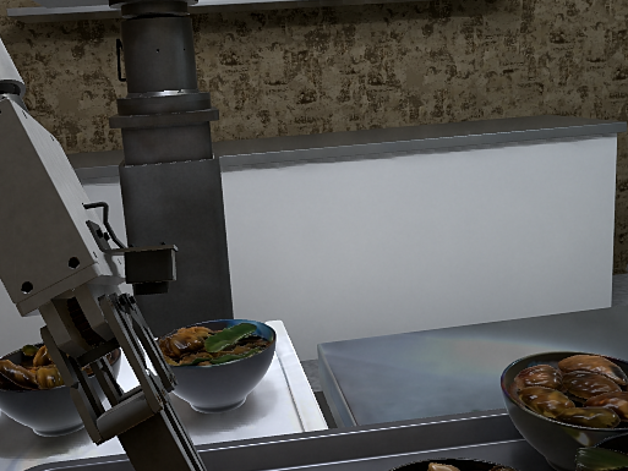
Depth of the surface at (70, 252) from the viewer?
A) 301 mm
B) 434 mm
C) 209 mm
A
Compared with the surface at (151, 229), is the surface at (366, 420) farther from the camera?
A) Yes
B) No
B
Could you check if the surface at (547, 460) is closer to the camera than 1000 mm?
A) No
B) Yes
B
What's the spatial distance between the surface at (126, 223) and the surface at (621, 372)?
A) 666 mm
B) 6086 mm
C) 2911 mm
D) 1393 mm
A
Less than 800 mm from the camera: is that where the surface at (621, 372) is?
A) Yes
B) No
A
